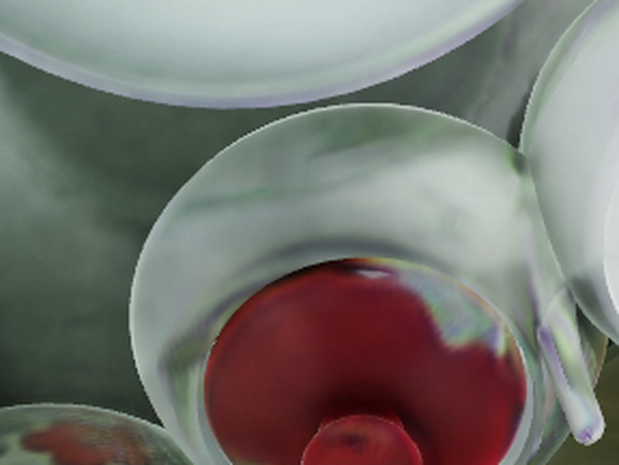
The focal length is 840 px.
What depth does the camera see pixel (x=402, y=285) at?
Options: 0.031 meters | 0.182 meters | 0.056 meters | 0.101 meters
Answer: 0.182 meters
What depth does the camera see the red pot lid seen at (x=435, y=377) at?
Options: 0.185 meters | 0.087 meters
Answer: 0.185 meters
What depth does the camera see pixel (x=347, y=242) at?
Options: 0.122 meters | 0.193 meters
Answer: 0.193 meters
